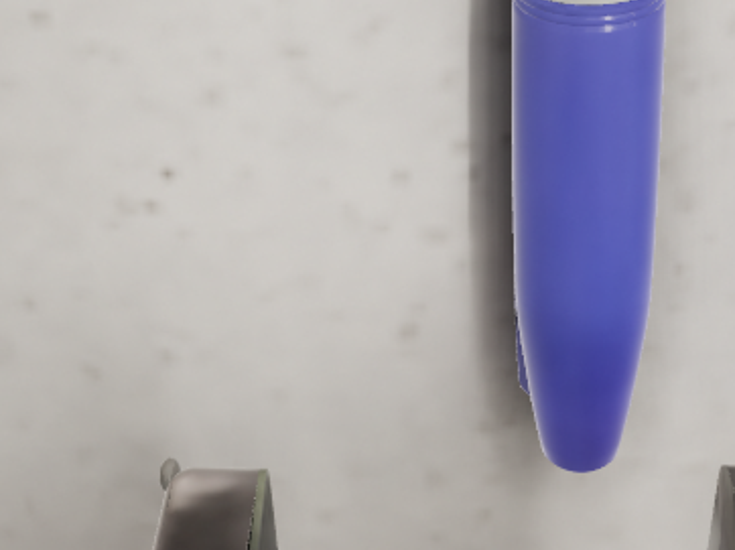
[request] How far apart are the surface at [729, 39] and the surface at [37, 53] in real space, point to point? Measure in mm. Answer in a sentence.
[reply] The surface at [729, 39] and the surface at [37, 53] are 62mm apart.
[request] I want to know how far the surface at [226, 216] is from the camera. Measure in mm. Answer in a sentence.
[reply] The estimated depth of the surface at [226, 216] from the camera is 135mm.
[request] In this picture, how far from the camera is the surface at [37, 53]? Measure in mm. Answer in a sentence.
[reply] The camera is separated from the surface at [37, 53] by 125mm.
